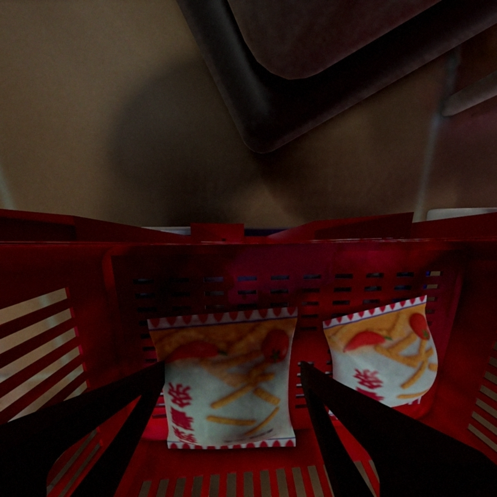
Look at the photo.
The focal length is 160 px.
Prompt: What lateral and vertical jog brings the TCP onto the line toward the surface at (403,296) (m)? A rough figure will do. Return JSON. Use signs: + is right and down.
Response: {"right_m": 0.14, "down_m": -0.04}

Prompt: Looking at the image, is the surface at (259,131) situated on the gripper's left or right? Return JSON.
Response: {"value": "right"}

Prompt: If we only count the gripper's forward direction, how far is the surface at (403,296) from the fingertips (m)? A rough figure will do. Return JSON.
Response: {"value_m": 0.03}

Prompt: To get my fingers lined up with the surface at (493,388), which way and how far do I move sideways (m)? A rough figure will do. Return JSON. Use signs: + is right.
Response: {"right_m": 0.20}

